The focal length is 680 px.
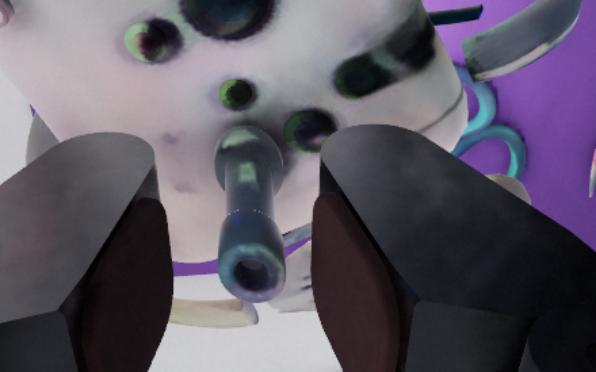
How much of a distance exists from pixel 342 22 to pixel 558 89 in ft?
0.938

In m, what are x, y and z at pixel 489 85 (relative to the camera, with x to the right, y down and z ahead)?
(0.106, -0.056, 0.384)

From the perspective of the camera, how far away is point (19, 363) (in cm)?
9.0

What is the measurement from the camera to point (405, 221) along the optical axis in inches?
4.10

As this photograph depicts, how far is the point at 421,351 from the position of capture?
95mm

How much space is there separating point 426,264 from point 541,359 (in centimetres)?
2.0

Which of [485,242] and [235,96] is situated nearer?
[485,242]

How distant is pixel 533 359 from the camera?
81 mm

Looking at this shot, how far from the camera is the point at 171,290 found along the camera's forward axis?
0.126m

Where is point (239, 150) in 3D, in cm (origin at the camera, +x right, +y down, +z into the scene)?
(-1.3, -0.8, 14.7)

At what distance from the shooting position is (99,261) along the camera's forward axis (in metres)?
0.097

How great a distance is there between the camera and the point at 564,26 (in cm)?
12.6

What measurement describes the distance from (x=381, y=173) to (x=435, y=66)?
41 mm

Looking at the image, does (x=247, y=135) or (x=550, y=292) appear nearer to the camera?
(x=550, y=292)

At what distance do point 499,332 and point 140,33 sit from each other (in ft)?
0.291

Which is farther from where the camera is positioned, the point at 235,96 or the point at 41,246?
the point at 235,96

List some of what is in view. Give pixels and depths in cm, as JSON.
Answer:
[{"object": "grey cylindrical post", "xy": [243, 257], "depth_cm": 12.0}]

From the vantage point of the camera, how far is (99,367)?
9.7 cm
